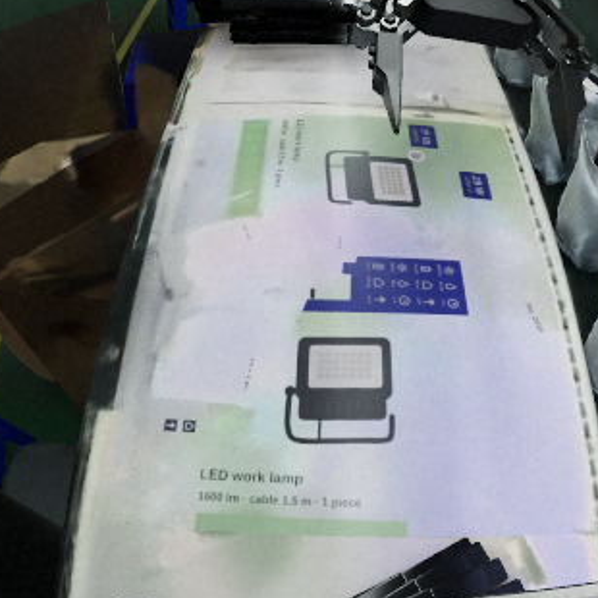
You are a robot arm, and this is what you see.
At what distance from the camera does pixel (523,164) appear, in metres? 0.594 m
i need the depth for pixel (506,168)
(in metres) 0.588 m
Please report the distance between the lens and pixel (193,344). (in metres) 0.456 m
Can you tell how far pixel (533,585) is from the camera, in metres? 0.337 m
